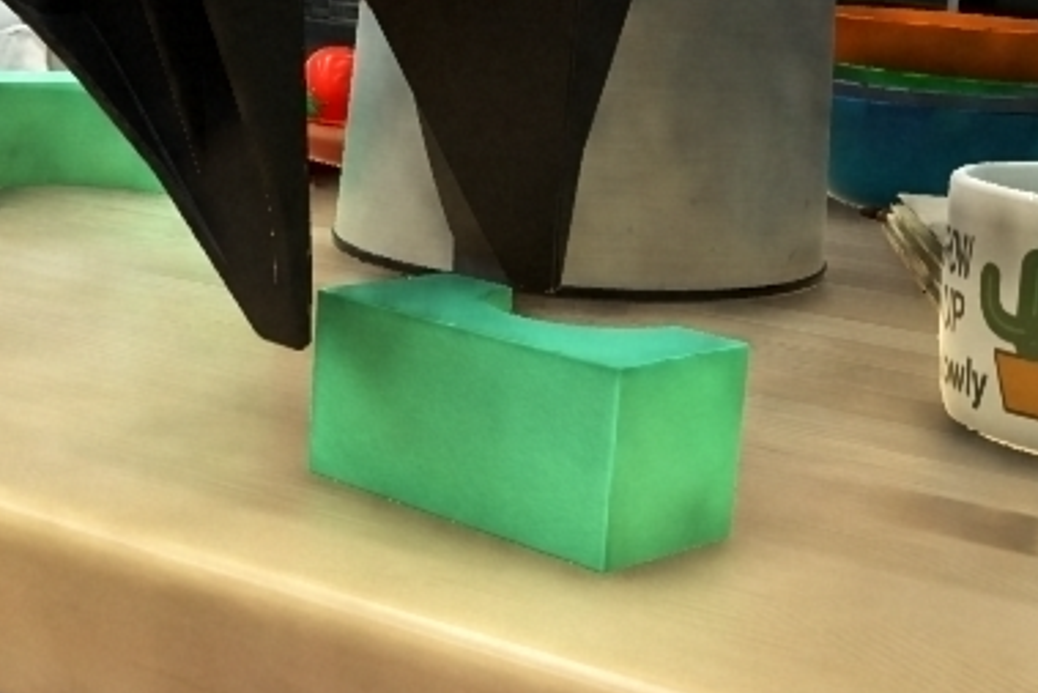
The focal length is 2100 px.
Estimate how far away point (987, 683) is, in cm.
31.6
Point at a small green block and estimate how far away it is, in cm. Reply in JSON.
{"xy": [581, 412], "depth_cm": 35.3}
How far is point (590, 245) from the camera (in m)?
0.58
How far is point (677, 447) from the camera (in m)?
0.36
